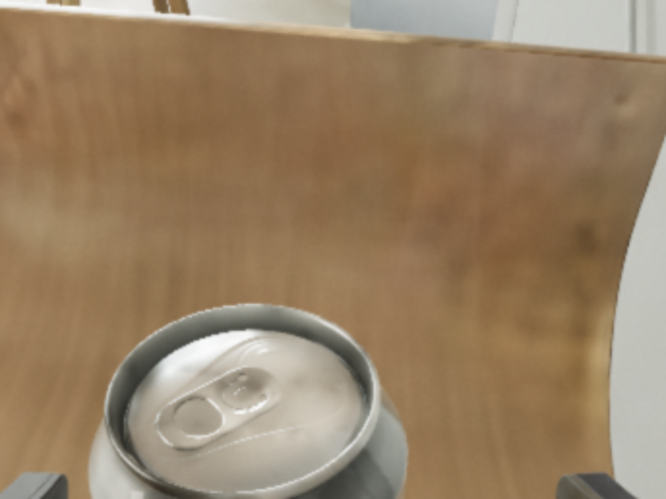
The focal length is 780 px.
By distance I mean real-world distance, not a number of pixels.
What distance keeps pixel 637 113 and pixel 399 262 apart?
0.11 metres

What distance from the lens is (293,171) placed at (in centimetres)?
33.5

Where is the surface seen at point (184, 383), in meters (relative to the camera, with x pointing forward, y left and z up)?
(0.158, 0.030, -0.027)

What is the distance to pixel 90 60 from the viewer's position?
0.32 metres

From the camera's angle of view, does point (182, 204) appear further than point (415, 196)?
Yes

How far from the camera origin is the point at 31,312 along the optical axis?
35.1 cm

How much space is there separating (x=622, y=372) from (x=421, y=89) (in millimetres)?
538

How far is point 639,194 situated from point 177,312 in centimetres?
19.9

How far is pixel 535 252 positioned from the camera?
330mm

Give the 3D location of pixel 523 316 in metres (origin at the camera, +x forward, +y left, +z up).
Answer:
(0.332, -0.080, -0.028)

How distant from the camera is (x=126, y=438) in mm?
151

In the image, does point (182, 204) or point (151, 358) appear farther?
point (182, 204)

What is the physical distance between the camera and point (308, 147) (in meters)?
0.33

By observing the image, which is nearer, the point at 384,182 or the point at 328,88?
the point at 328,88

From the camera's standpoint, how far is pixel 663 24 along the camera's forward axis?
0.60 meters

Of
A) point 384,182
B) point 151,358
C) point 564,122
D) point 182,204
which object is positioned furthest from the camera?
point 182,204

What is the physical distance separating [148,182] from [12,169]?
6.6 cm

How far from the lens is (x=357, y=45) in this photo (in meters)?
0.29

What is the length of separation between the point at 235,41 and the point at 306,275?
0.11 meters

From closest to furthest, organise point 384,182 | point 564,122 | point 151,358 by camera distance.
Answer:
point 151,358 < point 564,122 < point 384,182

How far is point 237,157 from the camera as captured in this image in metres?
0.34

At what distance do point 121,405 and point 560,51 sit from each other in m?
0.21

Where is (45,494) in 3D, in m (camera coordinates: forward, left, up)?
(0.121, 0.045, -0.039)
